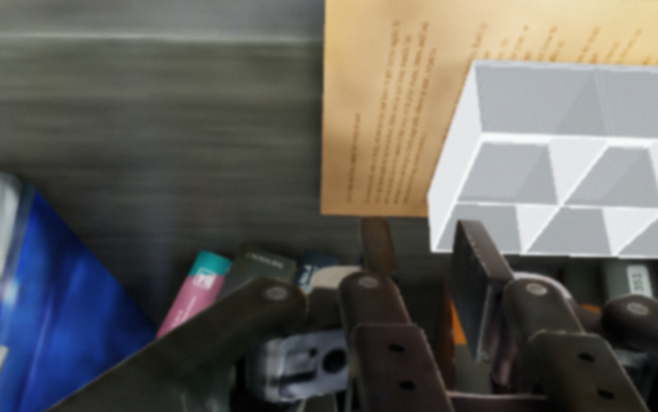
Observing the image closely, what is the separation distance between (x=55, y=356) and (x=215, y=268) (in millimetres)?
93

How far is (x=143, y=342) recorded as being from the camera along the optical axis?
46.6 cm

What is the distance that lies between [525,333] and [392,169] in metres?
0.15

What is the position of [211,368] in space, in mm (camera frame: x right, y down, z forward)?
(-18, 26, 98)

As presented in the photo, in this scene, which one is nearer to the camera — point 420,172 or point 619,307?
point 619,307

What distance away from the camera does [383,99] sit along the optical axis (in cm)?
21.5

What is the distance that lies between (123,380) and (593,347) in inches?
2.86

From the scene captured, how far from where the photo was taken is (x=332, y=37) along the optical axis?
0.617 feet

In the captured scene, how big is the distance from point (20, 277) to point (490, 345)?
0.23 meters

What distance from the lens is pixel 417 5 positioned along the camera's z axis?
17.6 centimetres

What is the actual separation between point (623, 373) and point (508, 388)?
1.57 inches

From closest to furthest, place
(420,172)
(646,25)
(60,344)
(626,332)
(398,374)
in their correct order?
(398,374) < (626,332) < (646,25) < (420,172) < (60,344)

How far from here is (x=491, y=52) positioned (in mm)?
193

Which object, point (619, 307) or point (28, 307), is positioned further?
point (28, 307)

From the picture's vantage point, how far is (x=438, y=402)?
0.273ft

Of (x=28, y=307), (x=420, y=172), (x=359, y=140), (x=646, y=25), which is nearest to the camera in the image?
(x=646, y=25)

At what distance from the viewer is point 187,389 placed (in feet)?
0.31

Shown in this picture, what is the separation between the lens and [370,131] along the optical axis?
23.2cm

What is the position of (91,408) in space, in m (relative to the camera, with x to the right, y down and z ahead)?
(-0.032, 0.028, 0.085)

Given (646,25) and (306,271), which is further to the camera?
(306,271)

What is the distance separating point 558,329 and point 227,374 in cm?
5.9

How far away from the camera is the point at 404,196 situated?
27.7 centimetres

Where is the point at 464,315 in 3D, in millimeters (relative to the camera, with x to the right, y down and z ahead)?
(33, 27, 151)
